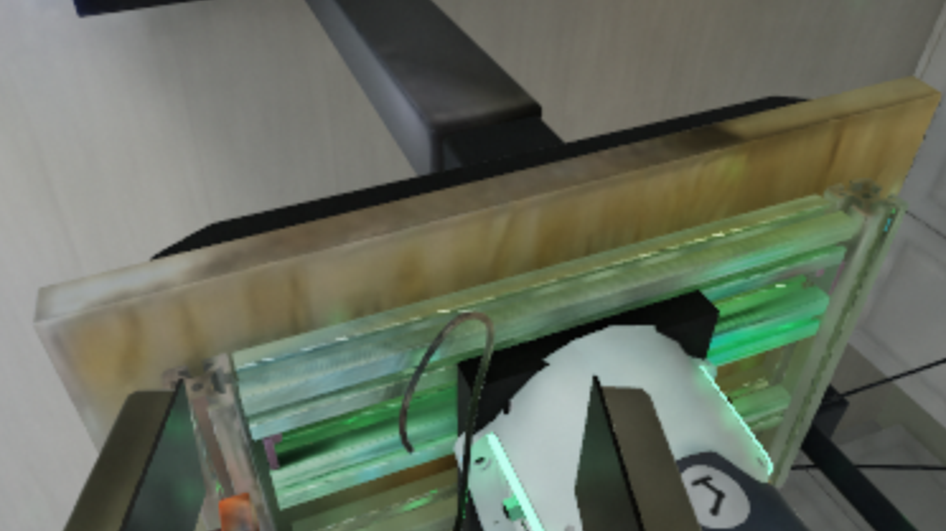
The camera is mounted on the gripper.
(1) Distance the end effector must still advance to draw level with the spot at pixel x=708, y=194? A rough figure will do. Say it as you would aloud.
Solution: Thirty-five centimetres
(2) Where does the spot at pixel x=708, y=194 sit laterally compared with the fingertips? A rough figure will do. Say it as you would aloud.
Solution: Right twenty centimetres
